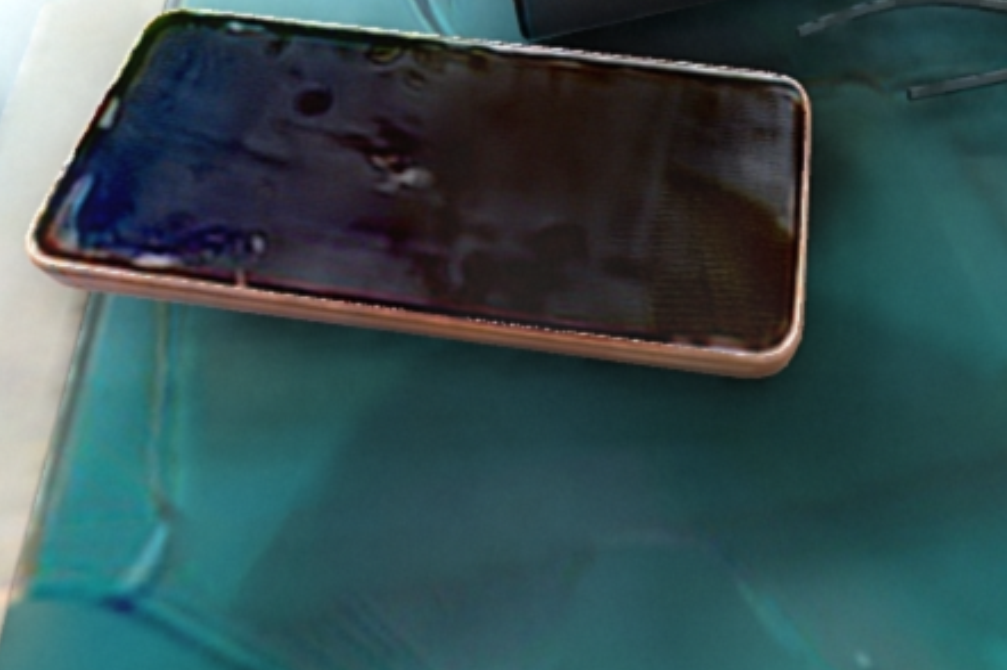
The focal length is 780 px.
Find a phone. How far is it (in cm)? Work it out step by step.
Position in the image: (538, 247)
Edge pixels: (82, 135), (806, 231)
Span in the image = sqrt((806 - 82)**2 + (231 - 135)**2) = 730 px
Real span ~ 16.1 cm
Depth = focal length * real span / span in the image = 780 * 16.1 / 730 = 17.2 cm
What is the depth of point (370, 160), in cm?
17.1
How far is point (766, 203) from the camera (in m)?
0.166
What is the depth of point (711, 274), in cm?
15.9
